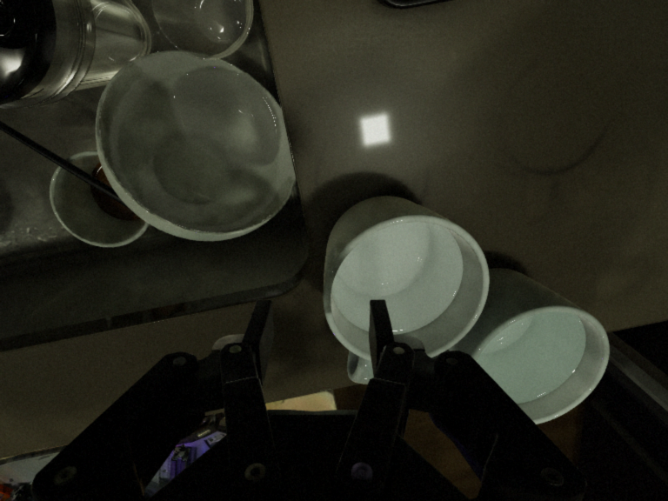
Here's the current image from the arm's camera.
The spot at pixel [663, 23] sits 245 mm from the camera.
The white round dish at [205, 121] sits 386 mm from the camera.
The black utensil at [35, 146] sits 339 mm from the camera.
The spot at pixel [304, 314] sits 299 mm from the camera.
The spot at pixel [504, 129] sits 260 mm from the camera.
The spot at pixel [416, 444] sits 1654 mm from the camera.
